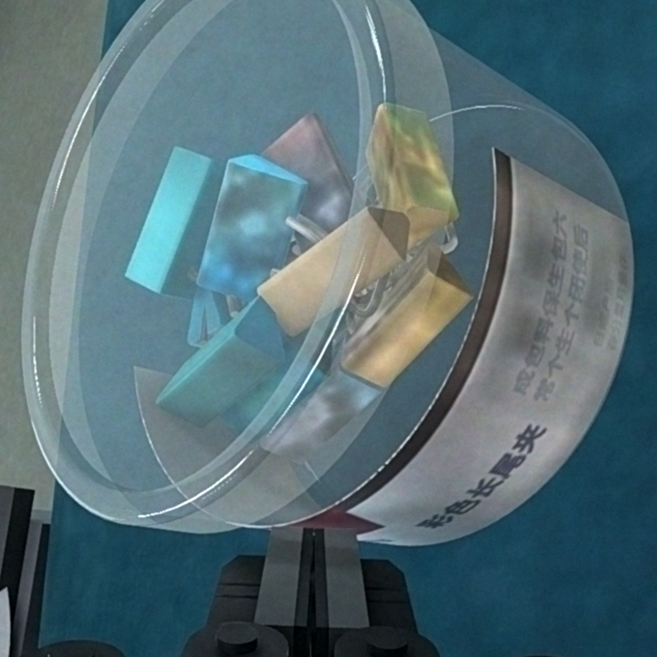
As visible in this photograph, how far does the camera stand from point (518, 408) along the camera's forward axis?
0.154 metres

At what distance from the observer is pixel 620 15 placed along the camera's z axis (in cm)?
31.9

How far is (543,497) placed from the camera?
11.69 inches

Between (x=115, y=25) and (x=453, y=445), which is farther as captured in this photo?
(x=115, y=25)

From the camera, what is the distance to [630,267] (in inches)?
6.63

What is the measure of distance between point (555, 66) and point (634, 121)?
0.122ft

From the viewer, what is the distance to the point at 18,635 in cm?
44.1

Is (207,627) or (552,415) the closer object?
(207,627)

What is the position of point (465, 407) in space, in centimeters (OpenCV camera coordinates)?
(2.1, 1.2, 14.7)

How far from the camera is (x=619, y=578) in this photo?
0.910ft

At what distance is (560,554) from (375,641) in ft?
0.635

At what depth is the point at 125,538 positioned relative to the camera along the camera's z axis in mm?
408

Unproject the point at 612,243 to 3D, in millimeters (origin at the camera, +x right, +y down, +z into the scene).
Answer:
(48, -14, 165)

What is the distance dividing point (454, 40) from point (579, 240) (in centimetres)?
22.0

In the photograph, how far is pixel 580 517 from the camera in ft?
0.947

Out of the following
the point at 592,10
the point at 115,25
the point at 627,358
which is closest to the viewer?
the point at 627,358

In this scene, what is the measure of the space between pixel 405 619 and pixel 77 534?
328 millimetres

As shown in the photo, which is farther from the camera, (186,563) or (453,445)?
(186,563)

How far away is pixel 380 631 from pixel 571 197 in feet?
0.264

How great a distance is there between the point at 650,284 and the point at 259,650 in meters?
0.216

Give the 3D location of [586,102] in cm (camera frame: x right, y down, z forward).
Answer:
(8.3, -7.3, 32.0)

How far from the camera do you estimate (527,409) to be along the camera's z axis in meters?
0.156

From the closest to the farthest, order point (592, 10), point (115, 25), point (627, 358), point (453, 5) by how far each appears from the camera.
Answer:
point (627, 358)
point (592, 10)
point (453, 5)
point (115, 25)
